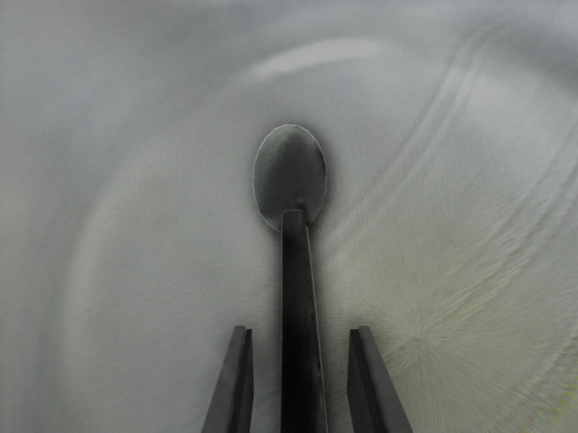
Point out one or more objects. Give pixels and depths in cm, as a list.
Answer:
- black utensil (300, 158): 19.2 cm

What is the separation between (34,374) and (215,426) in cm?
10.1

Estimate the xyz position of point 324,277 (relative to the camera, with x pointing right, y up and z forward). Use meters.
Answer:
(0.015, -0.026, 0.187)

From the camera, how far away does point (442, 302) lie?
184 mm

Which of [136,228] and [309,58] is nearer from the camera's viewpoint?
[136,228]

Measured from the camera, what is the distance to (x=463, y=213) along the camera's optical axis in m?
0.194

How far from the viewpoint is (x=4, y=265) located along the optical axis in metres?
0.171

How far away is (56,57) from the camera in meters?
0.172

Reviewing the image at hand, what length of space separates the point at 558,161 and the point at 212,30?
17.1cm

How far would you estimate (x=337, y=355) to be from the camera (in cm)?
17.8

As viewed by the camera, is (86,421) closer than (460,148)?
Yes

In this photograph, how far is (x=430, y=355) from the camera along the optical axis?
17.8 cm

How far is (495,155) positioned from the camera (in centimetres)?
20.1

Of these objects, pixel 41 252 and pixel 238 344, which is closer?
pixel 238 344

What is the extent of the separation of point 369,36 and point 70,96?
142 millimetres

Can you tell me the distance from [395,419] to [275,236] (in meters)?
0.095

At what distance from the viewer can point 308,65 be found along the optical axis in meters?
0.214

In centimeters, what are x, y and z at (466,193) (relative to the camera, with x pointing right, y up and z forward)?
(8.0, 1.0, 19.6)
